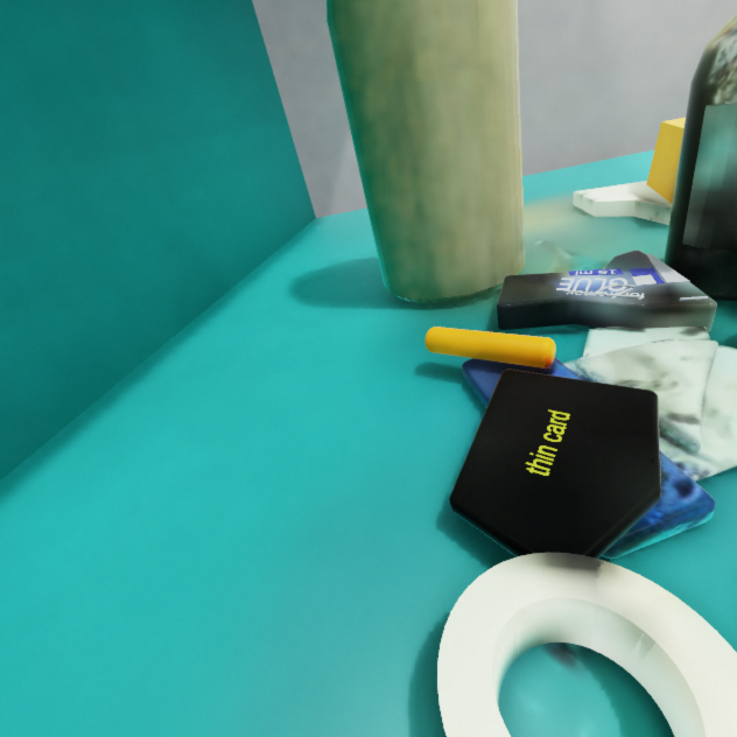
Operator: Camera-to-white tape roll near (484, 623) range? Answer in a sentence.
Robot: The depth is 81 millimeters.
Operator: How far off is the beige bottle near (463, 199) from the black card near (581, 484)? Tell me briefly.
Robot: Around 158 millimeters, point to point.
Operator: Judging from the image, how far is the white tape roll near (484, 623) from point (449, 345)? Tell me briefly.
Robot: About 112 millimeters, straight-line.
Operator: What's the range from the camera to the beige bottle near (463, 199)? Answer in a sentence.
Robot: The depth is 210 millimeters.
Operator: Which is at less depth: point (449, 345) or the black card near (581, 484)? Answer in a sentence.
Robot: The black card near (581, 484) is nearer.
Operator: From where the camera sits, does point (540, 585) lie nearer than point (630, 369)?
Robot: Yes.
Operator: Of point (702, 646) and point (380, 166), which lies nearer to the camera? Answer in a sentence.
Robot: Point (702, 646) is the nearer one.
